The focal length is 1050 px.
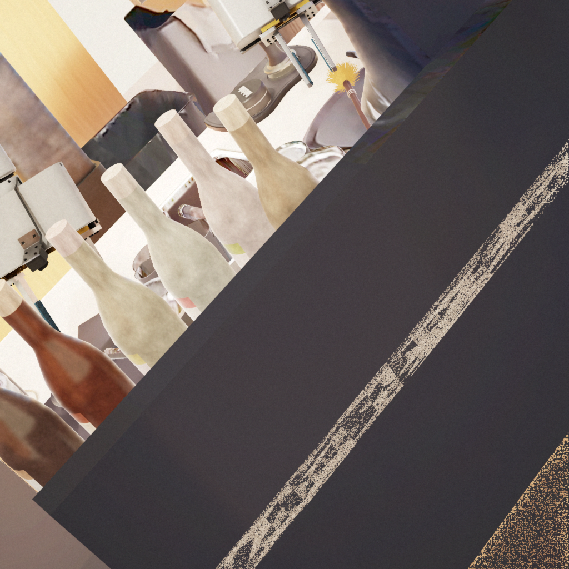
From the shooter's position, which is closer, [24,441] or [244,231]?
[24,441]

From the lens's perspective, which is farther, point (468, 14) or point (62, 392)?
point (468, 14)

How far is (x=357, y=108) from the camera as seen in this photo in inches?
58.22

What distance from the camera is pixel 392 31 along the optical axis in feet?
3.938

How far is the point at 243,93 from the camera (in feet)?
5.494

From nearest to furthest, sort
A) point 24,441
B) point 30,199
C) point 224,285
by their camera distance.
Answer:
point 24,441
point 224,285
point 30,199

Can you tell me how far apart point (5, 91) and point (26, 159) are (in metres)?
0.123

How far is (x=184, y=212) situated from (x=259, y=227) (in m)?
0.545

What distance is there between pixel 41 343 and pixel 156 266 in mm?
144

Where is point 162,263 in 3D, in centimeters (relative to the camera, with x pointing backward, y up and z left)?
(-107.2, 2.2, 12.4)

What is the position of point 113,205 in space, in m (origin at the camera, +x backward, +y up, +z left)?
(-1.981, 0.149, 0.322)

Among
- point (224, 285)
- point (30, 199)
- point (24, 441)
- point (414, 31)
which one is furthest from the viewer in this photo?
point (30, 199)

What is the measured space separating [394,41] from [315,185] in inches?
9.70

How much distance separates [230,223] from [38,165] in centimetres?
89.5

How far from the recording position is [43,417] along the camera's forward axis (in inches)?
40.34

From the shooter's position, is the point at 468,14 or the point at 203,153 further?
the point at 468,14

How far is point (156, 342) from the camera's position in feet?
3.474

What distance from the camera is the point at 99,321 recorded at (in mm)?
1443

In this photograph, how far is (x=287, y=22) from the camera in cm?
152.1

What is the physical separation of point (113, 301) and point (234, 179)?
7.12 inches

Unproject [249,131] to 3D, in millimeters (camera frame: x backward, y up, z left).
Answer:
(-1022, 148, 34)

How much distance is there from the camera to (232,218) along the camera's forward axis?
1095 mm

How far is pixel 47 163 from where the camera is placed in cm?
190.0
